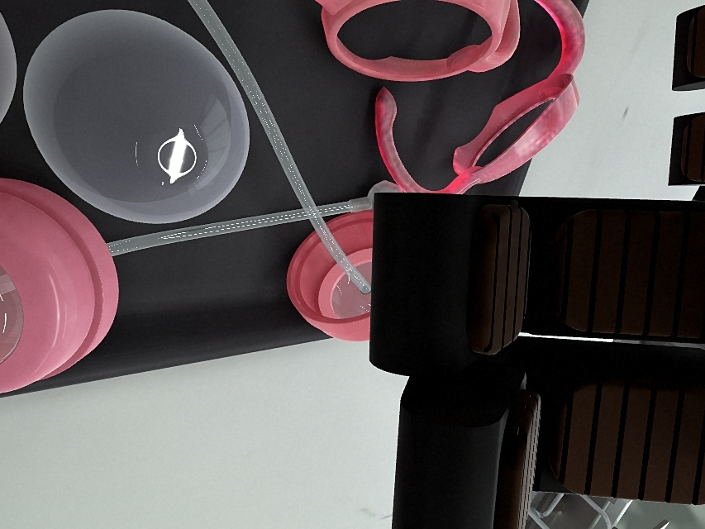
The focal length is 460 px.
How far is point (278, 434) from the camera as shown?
0.881 ft

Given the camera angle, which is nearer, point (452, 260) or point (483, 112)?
point (452, 260)

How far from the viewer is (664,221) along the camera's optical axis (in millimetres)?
61

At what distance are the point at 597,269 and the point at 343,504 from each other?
335 mm

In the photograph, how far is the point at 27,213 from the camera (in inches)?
4.79

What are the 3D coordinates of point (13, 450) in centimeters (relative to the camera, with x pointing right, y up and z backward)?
(-13.4, -7.4, -18.8)

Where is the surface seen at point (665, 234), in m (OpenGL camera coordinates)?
(0.043, 0.004, -0.061)

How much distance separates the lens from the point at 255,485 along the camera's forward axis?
27.8 cm

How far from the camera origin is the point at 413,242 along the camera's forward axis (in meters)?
0.047

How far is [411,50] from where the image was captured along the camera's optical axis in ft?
0.644

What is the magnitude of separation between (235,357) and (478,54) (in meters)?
0.172

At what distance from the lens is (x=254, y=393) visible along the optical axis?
0.243 metres

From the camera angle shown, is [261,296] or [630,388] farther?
[261,296]

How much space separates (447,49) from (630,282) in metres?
0.175

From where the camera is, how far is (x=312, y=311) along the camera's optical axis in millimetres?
188

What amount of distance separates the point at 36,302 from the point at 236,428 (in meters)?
0.153

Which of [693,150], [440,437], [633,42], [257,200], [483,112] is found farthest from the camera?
[633,42]
